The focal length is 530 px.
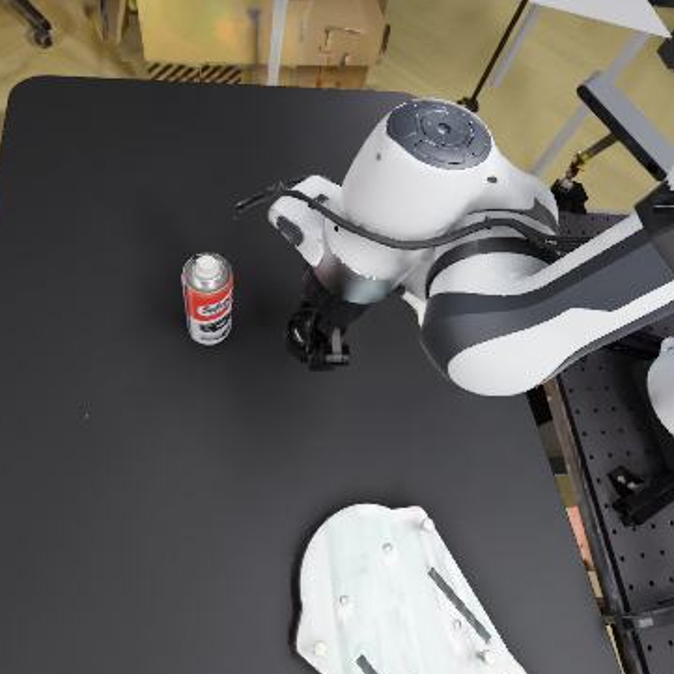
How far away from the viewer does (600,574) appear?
68.8cm

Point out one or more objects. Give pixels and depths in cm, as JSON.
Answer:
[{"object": "pale board", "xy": [372, 568], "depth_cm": 61.1}]

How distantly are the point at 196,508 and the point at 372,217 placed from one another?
411 mm

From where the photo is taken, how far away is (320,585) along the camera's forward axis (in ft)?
1.957

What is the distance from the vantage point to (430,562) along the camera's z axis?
0.623 m

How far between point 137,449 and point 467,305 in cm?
45.2

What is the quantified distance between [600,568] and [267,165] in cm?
72.8

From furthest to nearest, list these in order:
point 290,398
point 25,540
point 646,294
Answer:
point 290,398, point 25,540, point 646,294

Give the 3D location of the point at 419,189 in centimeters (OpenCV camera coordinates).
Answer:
(5.4, -9.7, 33.0)

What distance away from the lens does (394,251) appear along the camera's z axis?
0.388 meters

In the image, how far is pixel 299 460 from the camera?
660 millimetres

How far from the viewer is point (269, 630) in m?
0.593

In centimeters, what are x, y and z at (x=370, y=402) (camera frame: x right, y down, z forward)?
(4.6, 8.1, 70.3)

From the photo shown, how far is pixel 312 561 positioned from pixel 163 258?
422 millimetres

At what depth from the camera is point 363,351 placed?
72.8cm

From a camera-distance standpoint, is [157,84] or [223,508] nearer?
[223,508]

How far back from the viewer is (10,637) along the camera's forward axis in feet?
1.823

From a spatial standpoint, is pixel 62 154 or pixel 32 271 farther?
pixel 62 154
